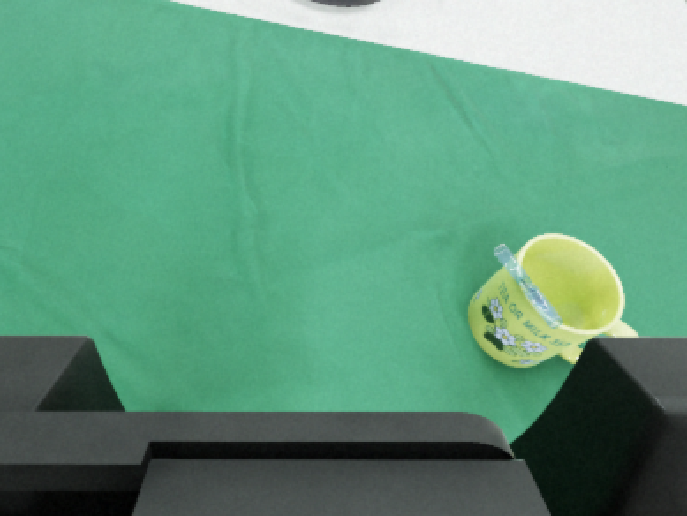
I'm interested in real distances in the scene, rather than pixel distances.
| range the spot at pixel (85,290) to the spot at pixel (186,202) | 12.6 cm. |
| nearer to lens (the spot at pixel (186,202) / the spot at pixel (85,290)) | The spot at pixel (85,290). |
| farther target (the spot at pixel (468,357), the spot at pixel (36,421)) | The spot at pixel (468,357). |
